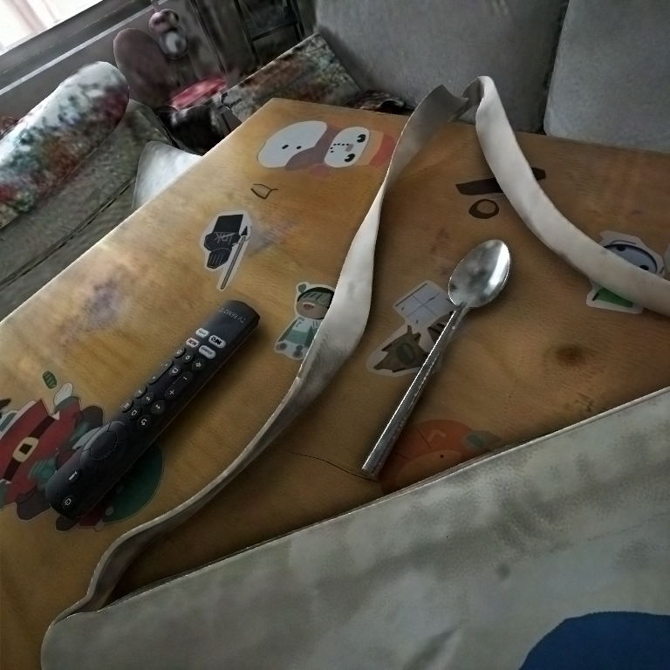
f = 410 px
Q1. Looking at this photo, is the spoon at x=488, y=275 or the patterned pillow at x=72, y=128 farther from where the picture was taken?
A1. That would be the patterned pillow.

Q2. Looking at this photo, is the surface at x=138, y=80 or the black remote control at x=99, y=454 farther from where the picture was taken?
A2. That would be the surface at x=138, y=80.

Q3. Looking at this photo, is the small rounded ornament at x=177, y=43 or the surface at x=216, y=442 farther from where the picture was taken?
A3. That would be the small rounded ornament at x=177, y=43.

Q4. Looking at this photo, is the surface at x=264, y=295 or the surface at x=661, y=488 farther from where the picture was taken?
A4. That would be the surface at x=264, y=295.

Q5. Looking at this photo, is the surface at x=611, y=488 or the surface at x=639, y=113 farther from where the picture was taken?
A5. That would be the surface at x=639, y=113.

